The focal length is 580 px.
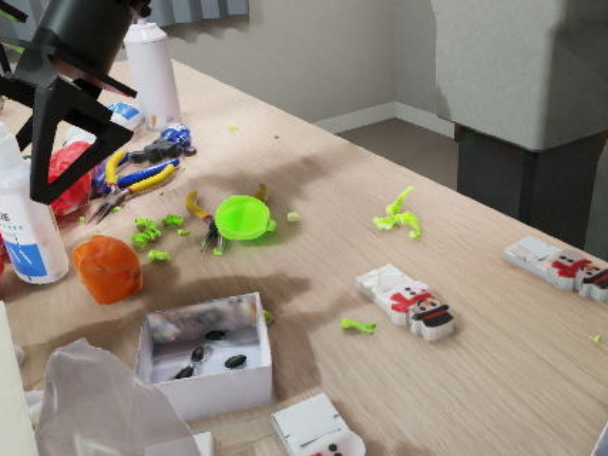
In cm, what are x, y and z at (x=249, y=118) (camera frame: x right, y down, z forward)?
(-7.3, -14.7, 78.8)

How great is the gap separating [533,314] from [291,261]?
18.1 cm

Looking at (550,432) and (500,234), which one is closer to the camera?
(550,432)

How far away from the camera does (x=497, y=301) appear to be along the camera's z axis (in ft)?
1.261

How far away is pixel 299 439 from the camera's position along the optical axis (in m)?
0.287

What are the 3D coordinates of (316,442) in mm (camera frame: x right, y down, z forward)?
(6, 103, 280)

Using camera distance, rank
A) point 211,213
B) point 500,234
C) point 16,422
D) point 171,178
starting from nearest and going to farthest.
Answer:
point 16,422
point 500,234
point 211,213
point 171,178

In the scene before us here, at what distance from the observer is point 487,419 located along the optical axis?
0.976ft

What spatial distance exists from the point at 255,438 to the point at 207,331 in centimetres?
9.3

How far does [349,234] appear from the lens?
19.02 inches

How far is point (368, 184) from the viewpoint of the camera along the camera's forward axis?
56.8 centimetres

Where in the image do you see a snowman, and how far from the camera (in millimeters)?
(551, 265), 393 millimeters

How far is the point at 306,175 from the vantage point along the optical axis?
23.61 inches

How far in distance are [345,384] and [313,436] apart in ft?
0.160

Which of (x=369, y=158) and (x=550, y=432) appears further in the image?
(x=369, y=158)

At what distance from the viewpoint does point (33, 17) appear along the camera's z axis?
2042mm

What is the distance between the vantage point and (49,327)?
406mm

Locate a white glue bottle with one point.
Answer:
(9, 204)

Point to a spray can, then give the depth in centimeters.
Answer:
(155, 89), 74.4 centimeters

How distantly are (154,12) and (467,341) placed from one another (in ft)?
7.205
